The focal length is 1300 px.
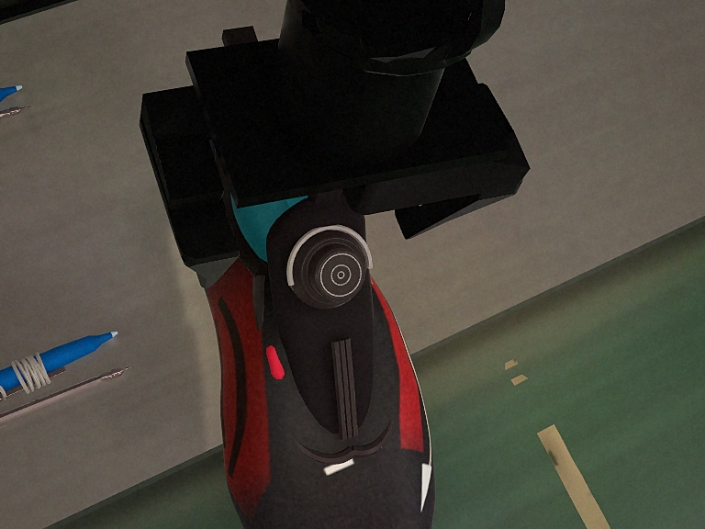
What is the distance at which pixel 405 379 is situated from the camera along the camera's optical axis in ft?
1.864

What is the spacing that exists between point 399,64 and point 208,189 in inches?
4.04

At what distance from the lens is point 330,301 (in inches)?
20.66

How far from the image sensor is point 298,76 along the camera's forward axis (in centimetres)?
42.7

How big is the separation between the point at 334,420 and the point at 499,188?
0.127 metres

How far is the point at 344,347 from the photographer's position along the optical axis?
0.536 m

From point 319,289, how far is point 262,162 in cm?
8.5

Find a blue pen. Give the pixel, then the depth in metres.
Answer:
(28, 368), 0.575 metres

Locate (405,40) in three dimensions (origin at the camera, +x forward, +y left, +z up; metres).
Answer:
(0.391, -0.016, 0.067)

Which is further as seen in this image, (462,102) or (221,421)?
(221,421)

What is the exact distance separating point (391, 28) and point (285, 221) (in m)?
0.140

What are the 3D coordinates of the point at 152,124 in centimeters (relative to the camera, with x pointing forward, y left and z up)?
(46.8, 7.2, 5.0)

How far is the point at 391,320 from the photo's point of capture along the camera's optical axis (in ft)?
1.853

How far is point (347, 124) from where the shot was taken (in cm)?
43.2

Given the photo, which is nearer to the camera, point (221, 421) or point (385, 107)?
point (385, 107)

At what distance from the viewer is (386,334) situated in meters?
0.560

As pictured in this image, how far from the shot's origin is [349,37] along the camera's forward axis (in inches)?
15.52

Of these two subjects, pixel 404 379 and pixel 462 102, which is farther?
pixel 404 379
